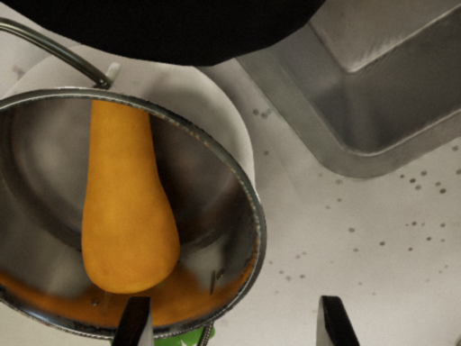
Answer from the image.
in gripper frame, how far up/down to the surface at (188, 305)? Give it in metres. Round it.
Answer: Down by 0.04 m.
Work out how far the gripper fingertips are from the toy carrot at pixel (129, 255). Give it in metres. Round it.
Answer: 0.08 m.
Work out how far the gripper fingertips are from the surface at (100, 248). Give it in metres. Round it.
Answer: 0.09 m.
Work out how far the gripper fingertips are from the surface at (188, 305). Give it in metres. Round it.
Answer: 0.08 m.
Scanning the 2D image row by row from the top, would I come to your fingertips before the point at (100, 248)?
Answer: No.
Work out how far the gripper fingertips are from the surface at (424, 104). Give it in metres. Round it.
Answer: 0.14 m.
